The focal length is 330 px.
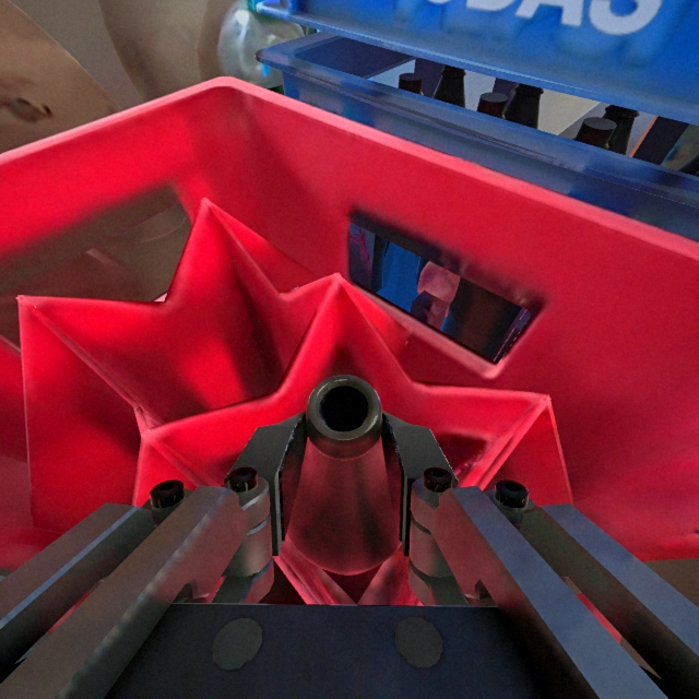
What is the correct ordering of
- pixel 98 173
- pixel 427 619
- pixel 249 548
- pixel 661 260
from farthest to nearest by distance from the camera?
pixel 98 173, pixel 661 260, pixel 249 548, pixel 427 619

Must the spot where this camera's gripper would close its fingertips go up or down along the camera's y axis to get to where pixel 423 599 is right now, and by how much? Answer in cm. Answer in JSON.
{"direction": "down", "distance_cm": 2.4}

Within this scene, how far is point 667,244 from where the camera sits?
14.7cm

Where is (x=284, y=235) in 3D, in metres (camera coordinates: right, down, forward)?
(-0.065, -0.114, 0.334)

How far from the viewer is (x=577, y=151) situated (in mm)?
180

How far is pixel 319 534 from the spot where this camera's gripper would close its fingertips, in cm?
8.1

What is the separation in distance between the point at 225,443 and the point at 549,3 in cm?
26.3

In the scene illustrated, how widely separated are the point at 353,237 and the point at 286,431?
0.920ft

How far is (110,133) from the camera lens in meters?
0.217

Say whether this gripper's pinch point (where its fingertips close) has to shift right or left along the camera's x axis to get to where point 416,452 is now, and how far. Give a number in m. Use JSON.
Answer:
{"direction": "right", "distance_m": 0.019}

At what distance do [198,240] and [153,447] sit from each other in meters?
0.131

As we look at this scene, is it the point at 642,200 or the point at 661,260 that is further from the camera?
the point at 642,200

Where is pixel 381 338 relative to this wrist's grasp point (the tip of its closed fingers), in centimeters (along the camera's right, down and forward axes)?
(1.8, -3.2, 3.2)

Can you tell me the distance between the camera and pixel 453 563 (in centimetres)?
5.3

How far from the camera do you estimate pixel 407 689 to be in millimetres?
33

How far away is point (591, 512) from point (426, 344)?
177mm

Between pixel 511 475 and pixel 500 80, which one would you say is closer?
pixel 511 475

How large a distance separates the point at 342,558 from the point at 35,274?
0.878 feet

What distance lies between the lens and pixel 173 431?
12.0 cm

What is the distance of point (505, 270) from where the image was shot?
20.2 centimetres

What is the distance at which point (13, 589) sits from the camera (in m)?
0.037

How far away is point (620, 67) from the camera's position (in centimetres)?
16.1

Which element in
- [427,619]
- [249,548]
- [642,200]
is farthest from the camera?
[642,200]

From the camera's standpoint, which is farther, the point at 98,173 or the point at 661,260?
the point at 98,173

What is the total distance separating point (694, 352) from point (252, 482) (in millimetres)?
215

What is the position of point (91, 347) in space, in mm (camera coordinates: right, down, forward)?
(-141, -1, 182)

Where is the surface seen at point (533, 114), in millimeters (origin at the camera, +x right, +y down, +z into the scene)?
(202, -259, 367)
